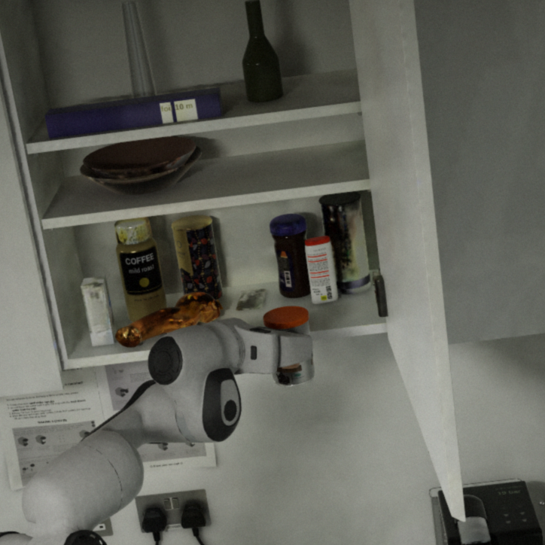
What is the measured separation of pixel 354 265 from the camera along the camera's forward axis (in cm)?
248.7

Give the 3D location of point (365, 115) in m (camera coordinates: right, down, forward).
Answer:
(0.147, -0.249, 2.179)

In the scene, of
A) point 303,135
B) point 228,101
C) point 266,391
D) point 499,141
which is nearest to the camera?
point 499,141

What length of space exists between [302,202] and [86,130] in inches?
18.60

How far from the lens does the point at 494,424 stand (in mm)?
2726

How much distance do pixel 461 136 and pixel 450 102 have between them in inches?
2.34

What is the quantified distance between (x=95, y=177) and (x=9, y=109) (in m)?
0.240

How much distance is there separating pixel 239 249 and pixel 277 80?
0.405 m

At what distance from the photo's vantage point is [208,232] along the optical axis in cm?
252.8

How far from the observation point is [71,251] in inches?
100.14

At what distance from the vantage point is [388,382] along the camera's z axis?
2.697m

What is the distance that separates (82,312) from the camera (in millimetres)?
2572

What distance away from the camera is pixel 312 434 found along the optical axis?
2.742 meters

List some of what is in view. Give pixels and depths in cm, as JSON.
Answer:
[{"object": "purple-blue flat box", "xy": [94, 119], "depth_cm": 227.7}, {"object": "white small carton", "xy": [97, 290], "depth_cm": 240.4}, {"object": "open cabinet door", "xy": [379, 74], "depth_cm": 188.2}, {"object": "glass coffee jar", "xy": [137, 257], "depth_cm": 246.3}, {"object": "red lidded white container", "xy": [317, 277], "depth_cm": 246.7}]

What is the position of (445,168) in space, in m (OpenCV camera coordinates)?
(0.280, -0.169, 2.231)

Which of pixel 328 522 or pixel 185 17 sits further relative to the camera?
pixel 328 522

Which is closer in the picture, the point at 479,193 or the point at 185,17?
the point at 479,193

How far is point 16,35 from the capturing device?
7.589 ft
